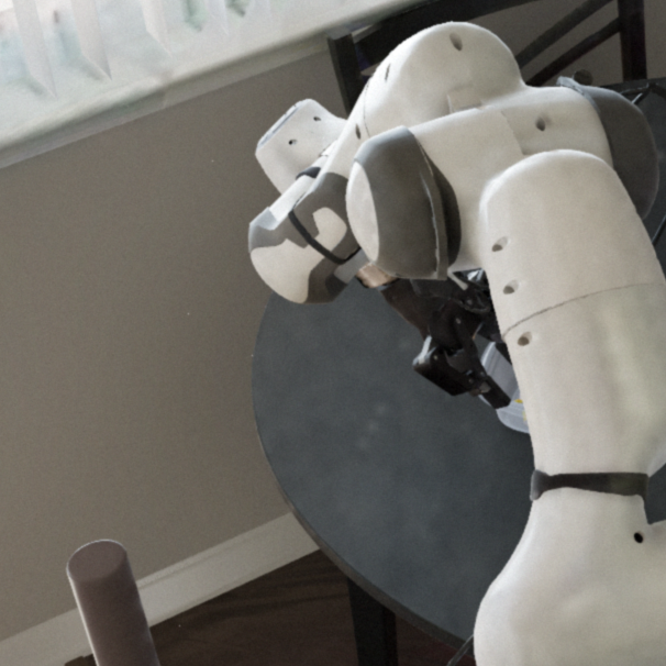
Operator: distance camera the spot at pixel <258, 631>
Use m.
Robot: 2.75 m
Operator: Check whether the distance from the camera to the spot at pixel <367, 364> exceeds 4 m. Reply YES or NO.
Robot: NO
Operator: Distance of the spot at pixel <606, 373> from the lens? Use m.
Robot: 1.14 m
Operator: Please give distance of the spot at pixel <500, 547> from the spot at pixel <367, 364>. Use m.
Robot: 0.32 m
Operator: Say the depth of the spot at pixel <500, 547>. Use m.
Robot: 1.80 m
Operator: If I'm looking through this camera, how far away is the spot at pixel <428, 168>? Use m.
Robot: 1.24 m
